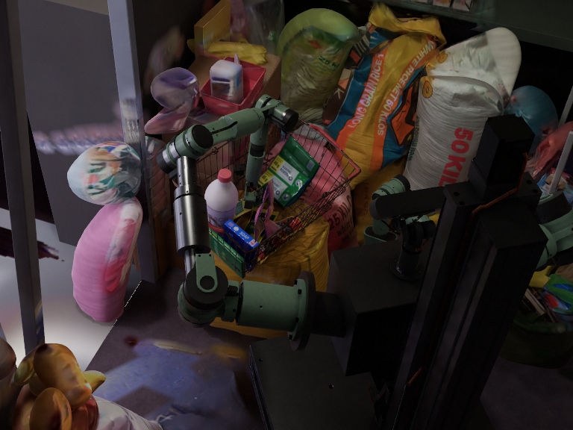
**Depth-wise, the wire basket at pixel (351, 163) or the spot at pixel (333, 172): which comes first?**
wire basket at pixel (351, 163)

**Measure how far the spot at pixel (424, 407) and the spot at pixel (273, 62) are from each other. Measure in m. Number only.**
1.26

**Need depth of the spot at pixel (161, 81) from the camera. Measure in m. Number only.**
2.12

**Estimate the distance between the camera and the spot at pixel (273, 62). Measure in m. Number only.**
2.38

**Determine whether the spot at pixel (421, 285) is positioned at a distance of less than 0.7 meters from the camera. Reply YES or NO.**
NO

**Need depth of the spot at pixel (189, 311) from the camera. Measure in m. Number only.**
1.54

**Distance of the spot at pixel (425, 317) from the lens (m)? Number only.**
1.33

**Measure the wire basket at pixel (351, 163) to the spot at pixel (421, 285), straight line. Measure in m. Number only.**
0.91

